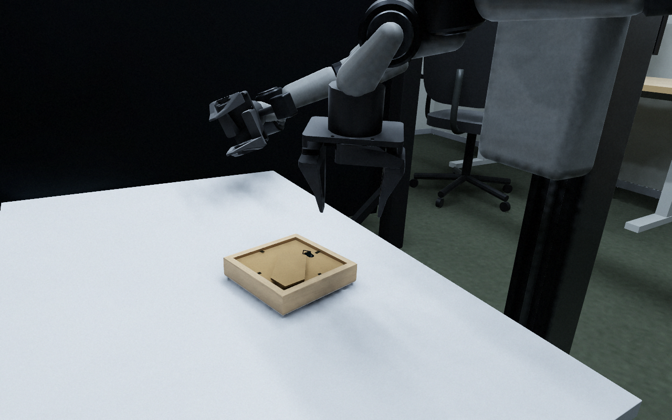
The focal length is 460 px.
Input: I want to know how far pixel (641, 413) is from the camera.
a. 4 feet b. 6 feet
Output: a
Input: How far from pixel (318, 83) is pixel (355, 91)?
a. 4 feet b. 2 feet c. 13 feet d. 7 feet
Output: b
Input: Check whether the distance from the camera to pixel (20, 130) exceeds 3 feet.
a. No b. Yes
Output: b
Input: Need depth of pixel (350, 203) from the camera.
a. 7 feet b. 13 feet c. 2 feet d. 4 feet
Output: a
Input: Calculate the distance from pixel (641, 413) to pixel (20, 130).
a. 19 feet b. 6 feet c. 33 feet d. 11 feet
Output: b
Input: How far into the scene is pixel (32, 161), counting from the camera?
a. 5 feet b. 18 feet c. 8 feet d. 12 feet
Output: a
